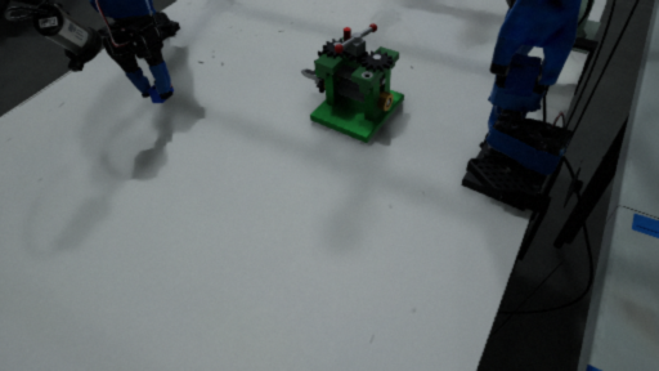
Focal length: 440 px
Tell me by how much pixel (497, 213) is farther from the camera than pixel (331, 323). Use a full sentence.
The distance from the camera to pixel (497, 213) minus the distance to pixel (331, 323) comes out to 7.5 cm.
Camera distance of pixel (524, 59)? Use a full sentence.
Pixel (524, 59) sits 47.8 cm from the camera.
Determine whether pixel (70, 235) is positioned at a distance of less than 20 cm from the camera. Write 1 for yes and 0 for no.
0
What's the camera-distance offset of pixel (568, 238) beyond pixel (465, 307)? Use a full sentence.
Pixel (568, 238) sits deeper in the scene than pixel (465, 307), by 50.7 cm.
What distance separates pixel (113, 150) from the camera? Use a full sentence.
The camera is separated from pixel (113, 150) by 63.0 cm.
